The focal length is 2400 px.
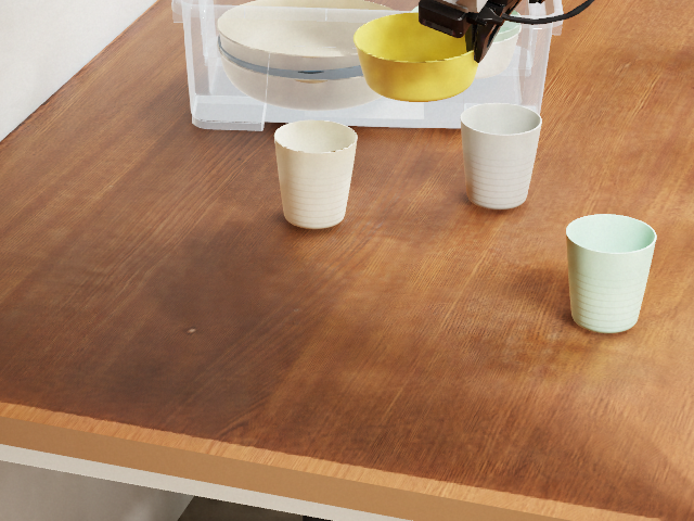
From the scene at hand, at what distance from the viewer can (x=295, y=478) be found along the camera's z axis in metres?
1.846

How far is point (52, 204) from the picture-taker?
2259 millimetres

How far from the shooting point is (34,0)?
241.5cm

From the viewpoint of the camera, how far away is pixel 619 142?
7.942ft

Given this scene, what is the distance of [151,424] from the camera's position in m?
1.899

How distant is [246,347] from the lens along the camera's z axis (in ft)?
6.615

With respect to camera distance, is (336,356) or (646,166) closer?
(336,356)

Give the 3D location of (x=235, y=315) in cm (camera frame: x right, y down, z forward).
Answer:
(-9.6, 4.7, 206.8)

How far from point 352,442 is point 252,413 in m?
0.091

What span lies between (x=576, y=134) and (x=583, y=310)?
1.413 ft

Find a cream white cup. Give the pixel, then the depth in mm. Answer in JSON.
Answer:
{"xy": [326, 178], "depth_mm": 2188}

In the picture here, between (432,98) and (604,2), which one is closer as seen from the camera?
(432,98)

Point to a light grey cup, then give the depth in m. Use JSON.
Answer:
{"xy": [510, 131], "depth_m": 2.293}

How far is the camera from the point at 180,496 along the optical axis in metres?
3.134

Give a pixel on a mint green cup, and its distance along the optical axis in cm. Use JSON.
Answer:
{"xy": [621, 252], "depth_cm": 207.7}

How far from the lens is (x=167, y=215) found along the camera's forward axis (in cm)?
224.3

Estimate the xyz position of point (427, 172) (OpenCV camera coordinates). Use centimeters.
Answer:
(7.9, -8.6, 234.6)

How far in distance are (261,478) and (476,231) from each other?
459 mm

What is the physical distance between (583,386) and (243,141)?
0.569m

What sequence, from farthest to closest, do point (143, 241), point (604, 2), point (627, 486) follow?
1. point (604, 2)
2. point (143, 241)
3. point (627, 486)
